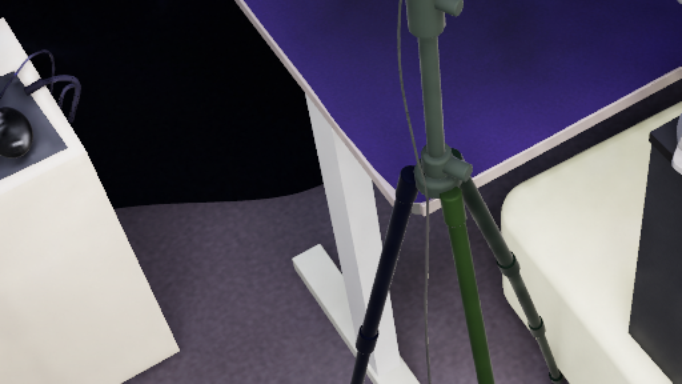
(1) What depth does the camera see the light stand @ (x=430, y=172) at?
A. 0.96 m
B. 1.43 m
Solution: B. 1.43 m
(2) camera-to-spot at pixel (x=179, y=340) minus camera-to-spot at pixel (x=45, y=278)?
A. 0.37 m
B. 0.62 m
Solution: A. 0.37 m
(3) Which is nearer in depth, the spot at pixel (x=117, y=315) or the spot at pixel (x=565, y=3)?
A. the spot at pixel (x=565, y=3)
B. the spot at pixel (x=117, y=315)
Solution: A. the spot at pixel (x=565, y=3)
